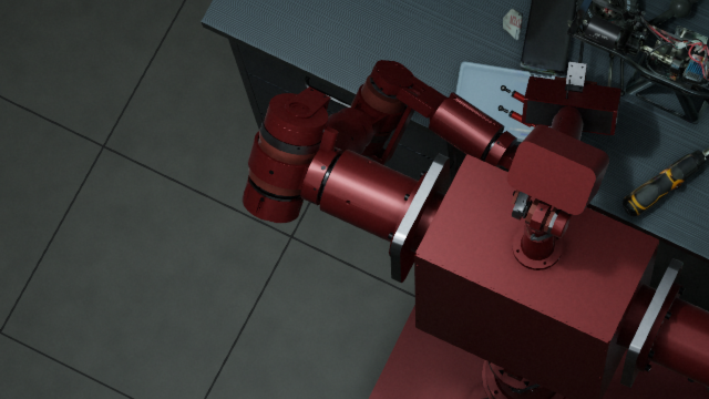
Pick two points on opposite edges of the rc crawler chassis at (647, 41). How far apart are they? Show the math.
Real size ≈ 7.4 cm
Opposite edges: (635, 68), (655, 26)
Size in pixels = √((655 − 635)² + (68 − 26)²) = 47 px
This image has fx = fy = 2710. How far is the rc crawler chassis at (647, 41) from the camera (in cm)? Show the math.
Distance = focal length × real size / size in pixels = 2710 × 7.4 / 47 = 426.7 cm
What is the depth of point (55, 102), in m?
5.121
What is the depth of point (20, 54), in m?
5.153
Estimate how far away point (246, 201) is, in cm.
378.8
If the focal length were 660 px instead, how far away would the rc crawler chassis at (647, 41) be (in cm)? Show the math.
Distance = focal length × real size / size in pixels = 660 × 7.4 / 47 = 103.9 cm
